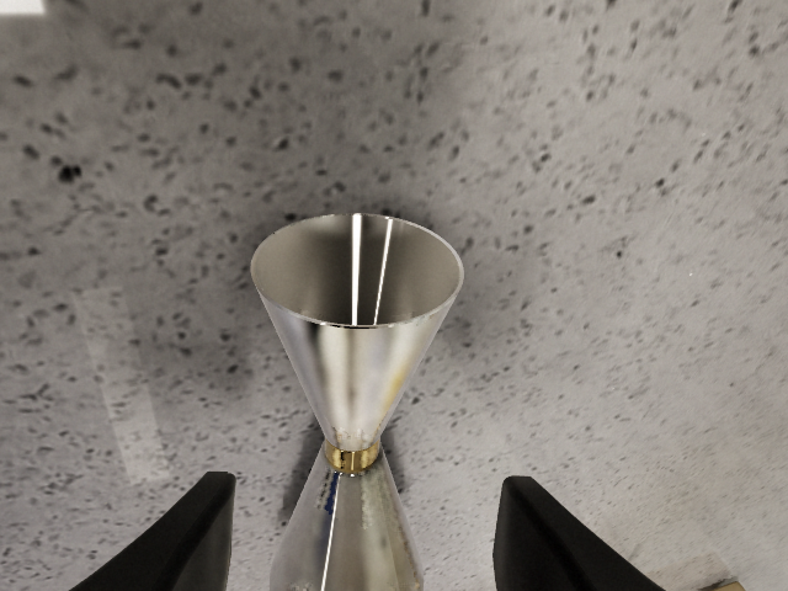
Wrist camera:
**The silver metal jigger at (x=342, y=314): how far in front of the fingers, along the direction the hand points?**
0.029 metres

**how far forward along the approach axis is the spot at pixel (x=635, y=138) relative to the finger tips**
0.046 metres

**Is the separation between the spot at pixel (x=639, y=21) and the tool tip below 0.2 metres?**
yes

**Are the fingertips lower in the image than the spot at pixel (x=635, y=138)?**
yes

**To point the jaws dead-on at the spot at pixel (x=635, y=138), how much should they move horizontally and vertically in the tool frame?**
right 0.068 metres, then up 0.073 metres

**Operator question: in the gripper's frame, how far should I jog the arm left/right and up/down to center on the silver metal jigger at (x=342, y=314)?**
left 0.005 metres, then up 0.033 metres

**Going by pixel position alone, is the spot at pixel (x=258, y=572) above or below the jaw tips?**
below

